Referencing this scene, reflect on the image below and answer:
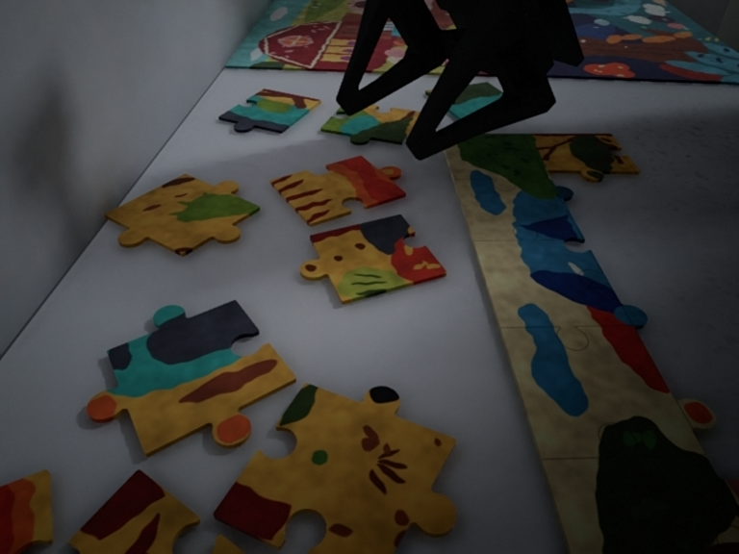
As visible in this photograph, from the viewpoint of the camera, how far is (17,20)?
0.220 m

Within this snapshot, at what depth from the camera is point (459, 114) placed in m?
0.396

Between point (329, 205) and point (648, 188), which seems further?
point (648, 188)

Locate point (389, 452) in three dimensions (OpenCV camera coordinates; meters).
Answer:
(0.007, 0.058, 0.185)

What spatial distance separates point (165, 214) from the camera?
29.3 centimetres

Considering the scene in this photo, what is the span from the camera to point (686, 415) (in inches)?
7.81

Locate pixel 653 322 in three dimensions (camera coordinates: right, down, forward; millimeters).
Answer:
(122, 20, 239)

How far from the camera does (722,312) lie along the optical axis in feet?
0.802

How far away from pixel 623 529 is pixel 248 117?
1.084 feet

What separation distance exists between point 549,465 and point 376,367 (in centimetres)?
7.1

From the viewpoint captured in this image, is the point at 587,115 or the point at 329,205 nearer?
the point at 329,205

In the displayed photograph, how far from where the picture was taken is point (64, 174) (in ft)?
0.841

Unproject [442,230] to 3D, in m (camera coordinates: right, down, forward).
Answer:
(0.038, -0.024, 0.290)

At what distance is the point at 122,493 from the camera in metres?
0.171

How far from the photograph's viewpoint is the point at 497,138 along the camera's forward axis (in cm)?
36.9

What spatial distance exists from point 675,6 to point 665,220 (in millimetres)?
582

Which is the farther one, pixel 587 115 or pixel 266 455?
pixel 587 115

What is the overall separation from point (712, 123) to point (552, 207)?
0.615ft

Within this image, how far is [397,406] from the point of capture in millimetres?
199

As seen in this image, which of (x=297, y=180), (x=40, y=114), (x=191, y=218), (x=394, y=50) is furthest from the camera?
(x=394, y=50)

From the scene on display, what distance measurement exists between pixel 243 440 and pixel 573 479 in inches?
4.28

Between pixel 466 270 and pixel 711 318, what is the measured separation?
0.351 feet

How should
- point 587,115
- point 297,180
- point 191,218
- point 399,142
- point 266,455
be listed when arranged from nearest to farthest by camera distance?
point 266,455, point 191,218, point 297,180, point 399,142, point 587,115
